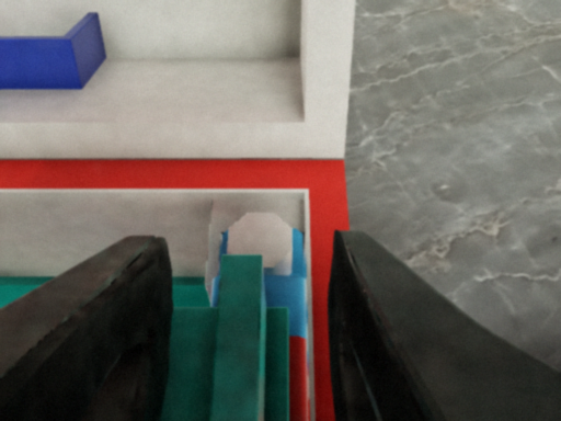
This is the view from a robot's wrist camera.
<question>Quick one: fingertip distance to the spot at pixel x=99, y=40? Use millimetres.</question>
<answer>108 millimeters</answer>
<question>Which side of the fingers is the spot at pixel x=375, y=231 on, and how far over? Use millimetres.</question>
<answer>42 millimeters right</answer>
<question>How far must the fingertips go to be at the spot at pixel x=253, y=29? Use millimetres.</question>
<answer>100 millimeters</answer>
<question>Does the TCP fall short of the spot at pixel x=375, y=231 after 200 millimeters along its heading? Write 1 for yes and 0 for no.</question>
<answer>0</answer>
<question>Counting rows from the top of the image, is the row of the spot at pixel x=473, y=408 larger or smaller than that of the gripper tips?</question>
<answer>larger</answer>
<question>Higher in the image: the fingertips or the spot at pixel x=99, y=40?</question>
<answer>the spot at pixel x=99, y=40</answer>
